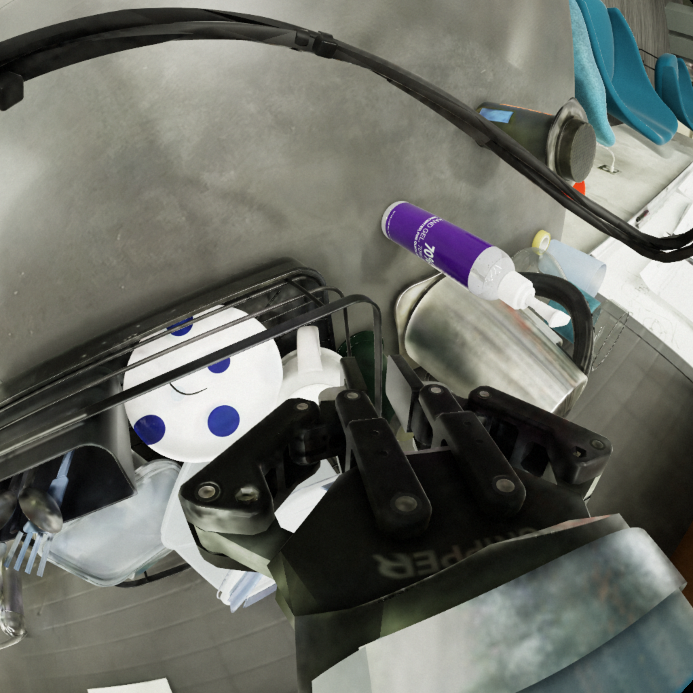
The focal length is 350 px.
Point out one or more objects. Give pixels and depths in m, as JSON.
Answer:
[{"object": "black dish rack", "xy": [296, 303], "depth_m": 0.359}, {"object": "purple bottle", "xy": [461, 259], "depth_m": 0.281}]

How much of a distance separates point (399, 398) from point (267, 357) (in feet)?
0.50

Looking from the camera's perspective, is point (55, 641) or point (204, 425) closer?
point (204, 425)

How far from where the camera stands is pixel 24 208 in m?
0.17

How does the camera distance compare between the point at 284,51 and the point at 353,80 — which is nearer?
the point at 284,51

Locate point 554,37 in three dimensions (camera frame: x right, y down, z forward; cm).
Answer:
(32.2, -44.6, 30.5)

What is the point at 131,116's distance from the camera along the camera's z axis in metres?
0.18

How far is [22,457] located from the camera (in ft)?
0.49

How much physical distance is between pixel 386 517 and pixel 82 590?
648mm

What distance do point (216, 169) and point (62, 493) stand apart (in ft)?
0.90

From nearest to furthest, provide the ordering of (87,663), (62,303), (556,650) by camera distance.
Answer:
1. (556,650)
2. (62,303)
3. (87,663)

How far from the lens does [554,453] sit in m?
0.10

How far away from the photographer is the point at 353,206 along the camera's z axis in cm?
33.6

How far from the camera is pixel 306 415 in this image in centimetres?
11.2

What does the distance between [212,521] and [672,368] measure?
734mm

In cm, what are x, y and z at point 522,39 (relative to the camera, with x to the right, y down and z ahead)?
(24.3, -39.5, 29.0)

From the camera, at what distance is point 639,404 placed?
1.401 feet

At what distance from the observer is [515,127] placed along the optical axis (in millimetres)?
295
